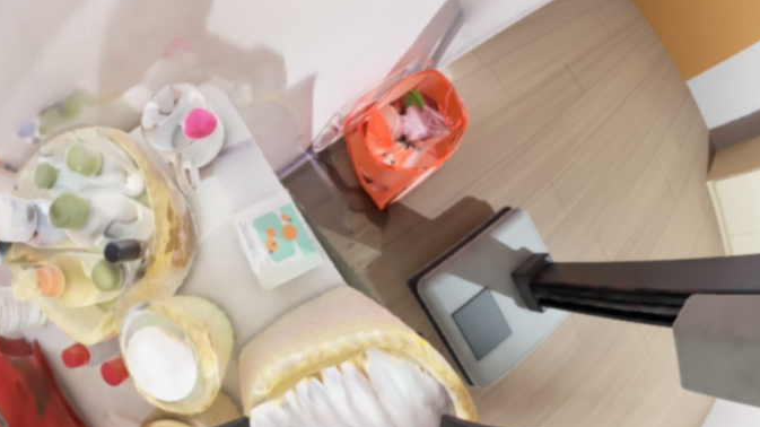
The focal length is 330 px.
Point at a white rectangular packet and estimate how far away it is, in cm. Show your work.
Location: (276, 263)
Opposite edges: (256, 203), (294, 277)
Size in pixels = sqrt((294 - 256)^2 + (277 - 203)^2) = 83 px
True size ≈ 7.0 cm
Depth = focal length * true size / size in pixels = 330 * 7.0 / 83 = 27.8 cm
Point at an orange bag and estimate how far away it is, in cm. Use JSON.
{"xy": [377, 170], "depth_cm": 97.9}
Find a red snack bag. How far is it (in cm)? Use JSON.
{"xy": [12, 384], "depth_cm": 20.4}
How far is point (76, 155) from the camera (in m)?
0.20
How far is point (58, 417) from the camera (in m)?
0.24
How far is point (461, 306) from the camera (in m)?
0.94
